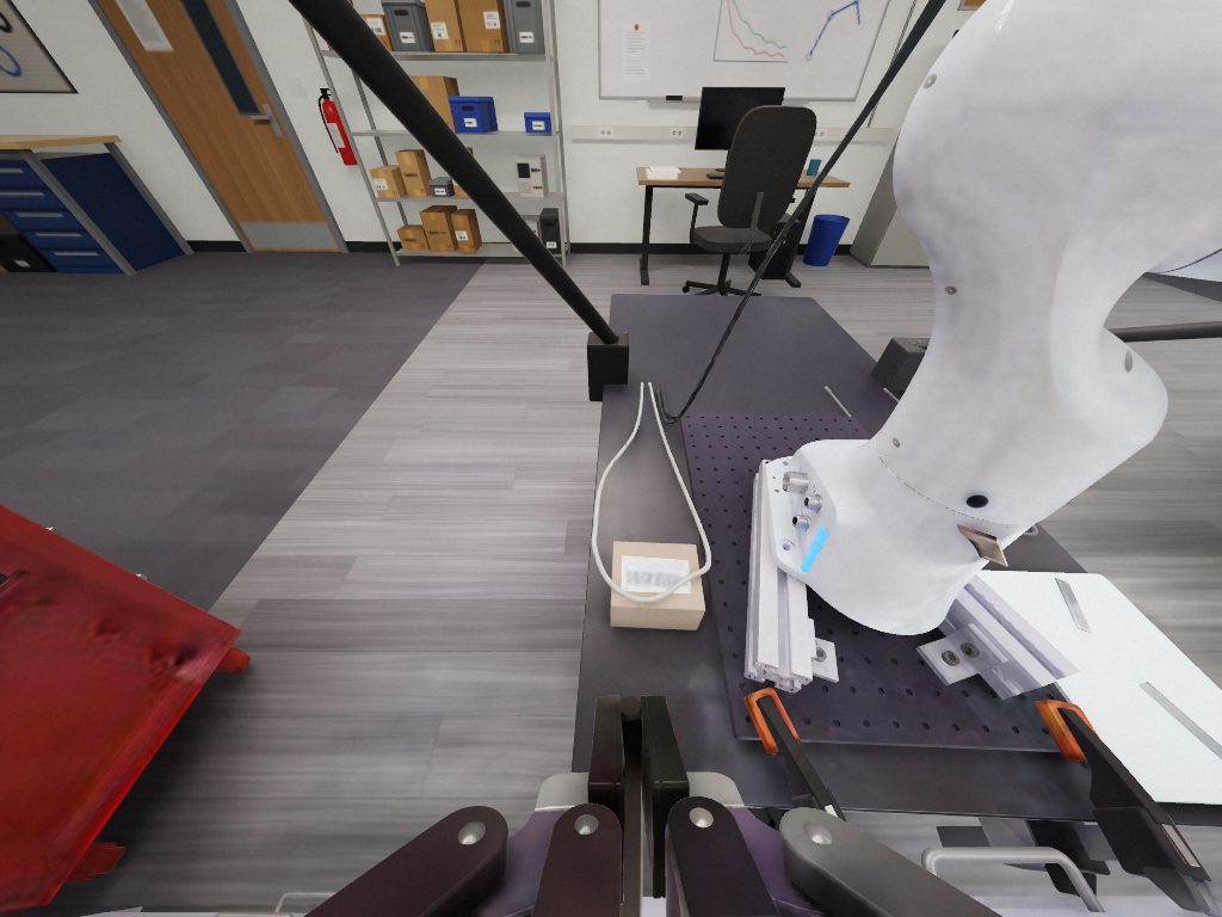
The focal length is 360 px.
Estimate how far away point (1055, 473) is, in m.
0.203
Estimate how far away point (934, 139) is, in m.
0.166
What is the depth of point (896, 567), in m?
0.288
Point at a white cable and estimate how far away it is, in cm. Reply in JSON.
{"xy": [647, 598], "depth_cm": 34.6}
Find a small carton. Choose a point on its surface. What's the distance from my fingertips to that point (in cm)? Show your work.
Where the fingertips would meet: pixel (628, 730), depth: about 10.6 cm
Small carton: pixel (645, 570), depth: about 37.2 cm
Forward = object depth - fingertip depth = 37.2 - 10.6 = 26.6 cm
Right of the fingertips: about 3.0 cm
Down from the fingertips: about 3.5 cm
Distance = sqrt(forward^2 + right^2 + down^2) = sqrt(26.6^2 + 3.0^2 + 3.5^2) = 27.0 cm
